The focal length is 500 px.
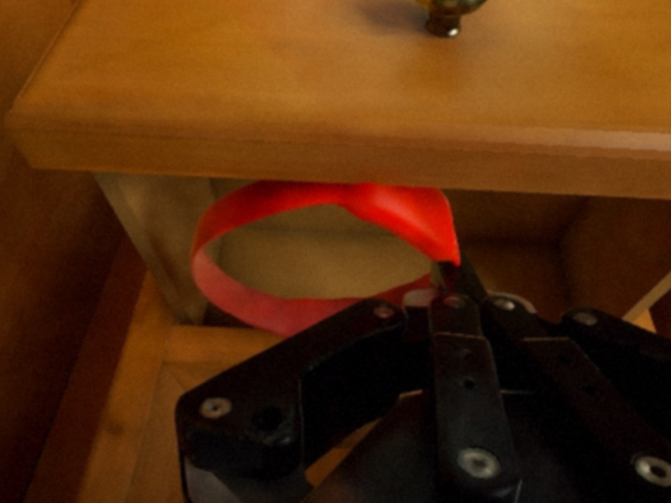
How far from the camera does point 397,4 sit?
0.471 feet

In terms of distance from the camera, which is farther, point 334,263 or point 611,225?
point 334,263

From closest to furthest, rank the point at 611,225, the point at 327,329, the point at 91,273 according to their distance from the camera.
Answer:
the point at 327,329 → the point at 611,225 → the point at 91,273

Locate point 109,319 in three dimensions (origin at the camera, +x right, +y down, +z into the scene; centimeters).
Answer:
(-16.5, 5.0, 37.2)

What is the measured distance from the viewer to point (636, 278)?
191mm

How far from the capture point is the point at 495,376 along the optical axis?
91mm

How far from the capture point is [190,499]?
93mm

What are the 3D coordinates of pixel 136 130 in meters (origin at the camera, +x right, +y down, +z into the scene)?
(-0.047, -0.029, 0.120)

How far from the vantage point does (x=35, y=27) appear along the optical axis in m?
0.29

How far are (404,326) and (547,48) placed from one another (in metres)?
0.08

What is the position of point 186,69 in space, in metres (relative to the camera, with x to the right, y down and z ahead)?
(-0.037, -0.046, 0.126)

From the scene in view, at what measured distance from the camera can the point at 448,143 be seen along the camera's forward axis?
11.7 cm

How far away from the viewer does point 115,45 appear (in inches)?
5.17

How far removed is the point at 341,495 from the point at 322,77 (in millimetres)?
94

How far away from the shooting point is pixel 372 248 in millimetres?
264

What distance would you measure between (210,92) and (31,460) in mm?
296

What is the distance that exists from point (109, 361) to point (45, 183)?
0.417 feet

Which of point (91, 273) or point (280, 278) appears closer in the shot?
point (280, 278)

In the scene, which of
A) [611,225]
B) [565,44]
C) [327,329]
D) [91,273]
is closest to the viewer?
[327,329]

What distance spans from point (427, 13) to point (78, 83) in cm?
9.4

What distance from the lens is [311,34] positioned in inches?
5.32

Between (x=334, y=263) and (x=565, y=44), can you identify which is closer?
(x=565, y=44)

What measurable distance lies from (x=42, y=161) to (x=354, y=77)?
0.270 ft
